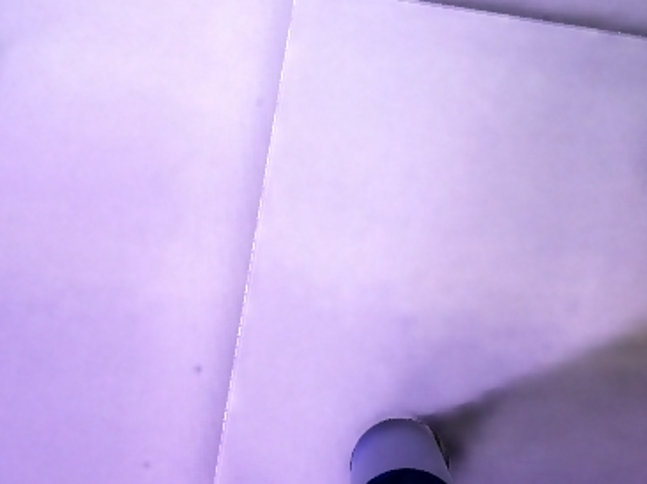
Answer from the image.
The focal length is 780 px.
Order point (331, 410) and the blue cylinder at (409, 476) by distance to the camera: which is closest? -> blue cylinder at (409, 476)
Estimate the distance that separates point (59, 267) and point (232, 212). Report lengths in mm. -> 35
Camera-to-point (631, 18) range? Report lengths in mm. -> 149
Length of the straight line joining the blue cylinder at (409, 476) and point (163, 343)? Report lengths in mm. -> 68
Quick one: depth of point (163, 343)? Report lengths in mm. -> 150
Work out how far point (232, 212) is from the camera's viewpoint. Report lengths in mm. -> 151
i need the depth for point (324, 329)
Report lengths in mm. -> 135
